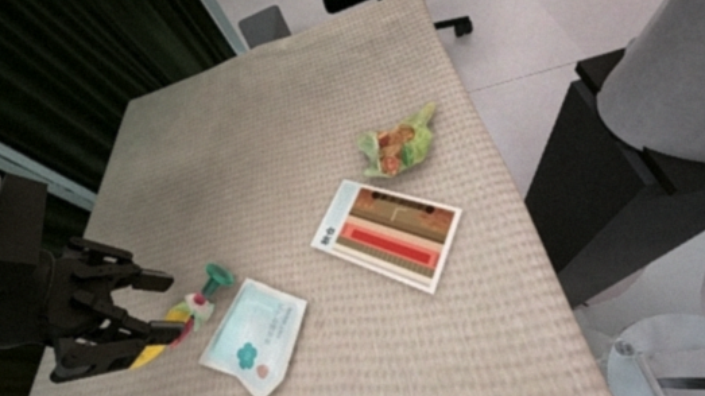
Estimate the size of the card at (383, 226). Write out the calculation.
Physical span ≈ 13.8 cm
Edges: (330, 205), (447, 251)
Span in pixels = √((447 − 330)² + (251 − 205)²) = 126 px
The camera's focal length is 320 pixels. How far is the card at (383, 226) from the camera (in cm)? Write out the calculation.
Distance from the camera = focal length × physical span ÷ span in pixels = 320 × 13.8 ÷ 126 = 35.0 cm
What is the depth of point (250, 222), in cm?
41.7
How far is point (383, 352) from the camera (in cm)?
29.4
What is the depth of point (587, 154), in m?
0.37
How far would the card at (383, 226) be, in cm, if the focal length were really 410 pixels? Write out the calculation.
Distance from the camera = focal length × physical span ÷ span in pixels = 410 × 13.8 ÷ 126 = 44.9 cm
